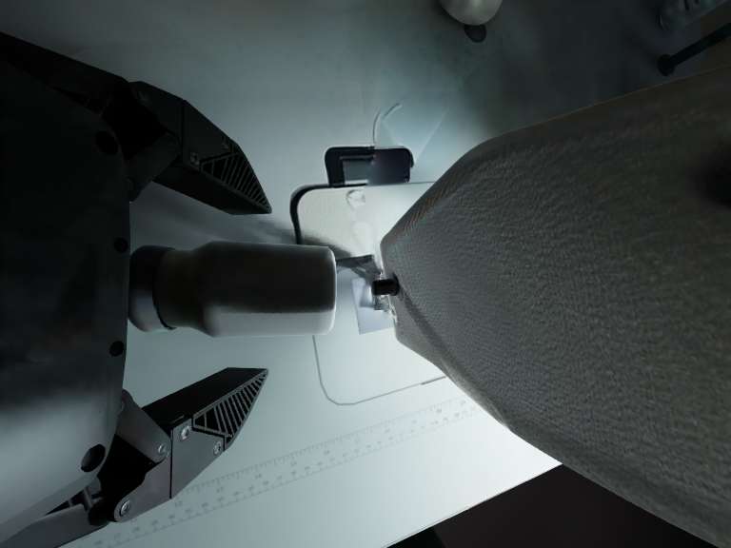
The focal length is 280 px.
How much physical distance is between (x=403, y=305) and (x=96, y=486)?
0.404ft

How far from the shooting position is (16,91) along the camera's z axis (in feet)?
0.159

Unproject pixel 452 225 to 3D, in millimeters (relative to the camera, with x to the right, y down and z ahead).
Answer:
(29, -16, 94)

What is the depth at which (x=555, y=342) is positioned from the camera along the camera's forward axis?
0.064 metres

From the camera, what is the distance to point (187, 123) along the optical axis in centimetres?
10.6

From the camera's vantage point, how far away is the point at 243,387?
5.64 inches

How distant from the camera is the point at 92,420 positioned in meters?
0.060

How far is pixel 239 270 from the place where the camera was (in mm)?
150

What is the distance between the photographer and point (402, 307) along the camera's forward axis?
5.70 inches

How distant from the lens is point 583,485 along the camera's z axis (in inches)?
51.39

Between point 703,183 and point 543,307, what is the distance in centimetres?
3.4

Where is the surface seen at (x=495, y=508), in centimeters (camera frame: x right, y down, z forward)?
(53.1, 95.8, 115.9)

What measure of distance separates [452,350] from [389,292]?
4.8cm

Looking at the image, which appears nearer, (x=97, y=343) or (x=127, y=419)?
(x=97, y=343)

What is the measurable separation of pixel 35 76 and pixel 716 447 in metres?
0.149

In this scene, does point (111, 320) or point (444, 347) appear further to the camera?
point (444, 347)

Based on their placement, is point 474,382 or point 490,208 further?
point 474,382
